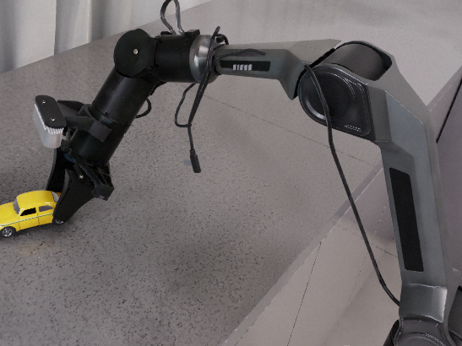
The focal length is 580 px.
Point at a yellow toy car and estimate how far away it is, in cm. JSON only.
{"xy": [13, 215], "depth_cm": 73.2}
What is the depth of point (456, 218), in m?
1.947
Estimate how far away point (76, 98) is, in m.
1.068
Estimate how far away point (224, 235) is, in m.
0.792
